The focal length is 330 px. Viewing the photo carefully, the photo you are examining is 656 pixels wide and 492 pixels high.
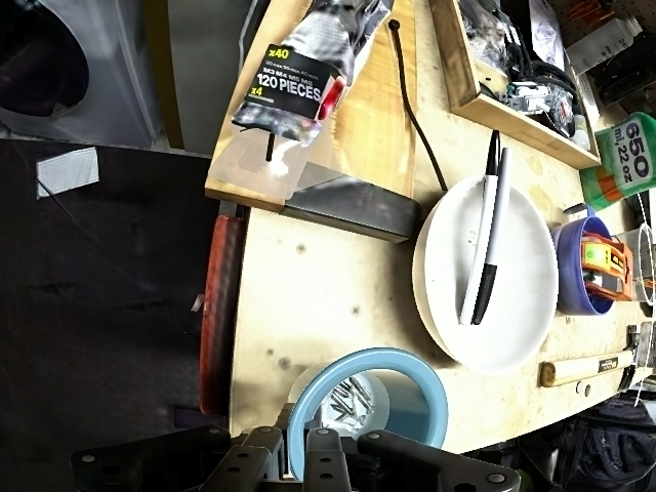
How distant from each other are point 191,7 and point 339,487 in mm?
714

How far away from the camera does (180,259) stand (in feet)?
3.44

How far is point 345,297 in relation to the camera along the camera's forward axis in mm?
220

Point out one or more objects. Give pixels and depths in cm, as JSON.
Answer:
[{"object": "long red bar", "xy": [213, 385], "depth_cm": 20.7}, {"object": "light switch", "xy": [536, 100], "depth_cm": 27.1}]

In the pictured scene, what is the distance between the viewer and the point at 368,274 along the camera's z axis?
22.8cm

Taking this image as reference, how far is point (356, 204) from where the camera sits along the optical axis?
0.21 meters

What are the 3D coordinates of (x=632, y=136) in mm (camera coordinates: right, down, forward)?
(384, -138, 274)

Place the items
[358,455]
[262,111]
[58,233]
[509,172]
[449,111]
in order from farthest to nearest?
[58,233] > [449,111] > [509,172] > [262,111] > [358,455]

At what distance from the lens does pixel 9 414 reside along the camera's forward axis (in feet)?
2.31

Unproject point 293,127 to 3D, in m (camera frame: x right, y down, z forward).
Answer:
(-0.020, -0.068, 0.181)

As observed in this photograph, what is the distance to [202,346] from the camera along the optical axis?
0.693 ft

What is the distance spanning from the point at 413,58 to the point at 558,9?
417mm

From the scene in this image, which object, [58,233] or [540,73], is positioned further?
[58,233]

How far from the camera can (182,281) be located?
3.407 ft

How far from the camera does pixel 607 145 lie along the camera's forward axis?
0.31m

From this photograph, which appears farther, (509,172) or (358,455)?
(509,172)

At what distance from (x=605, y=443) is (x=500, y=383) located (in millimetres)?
953

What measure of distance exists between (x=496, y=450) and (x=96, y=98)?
1779 mm
